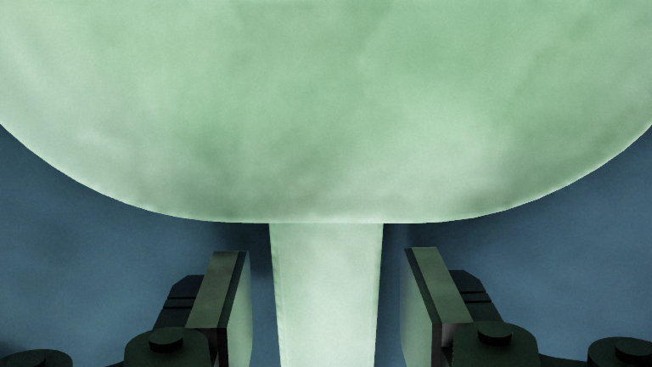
**Given the gripper's current pointing direction, how far ahead of the fingertips is the surface at <501, 281>?**
1.6 cm

**What is the fingertip distance to the surface at <540, 231>?
A: 9.7 cm B: 4.7 cm**
B

**Sideways and up-down adjustment to point the claw at the surface at <539, 338>?
A: right 5.1 cm; up 2.0 cm B: left 5.1 cm; up 2.0 cm C: right 5.1 cm; down 2.0 cm D: left 5.1 cm; down 2.0 cm**
C

**Distance from the jaw tips to the surface at <539, 338> along the approach axis?
A: 3.9 cm B: 2.4 cm**
B

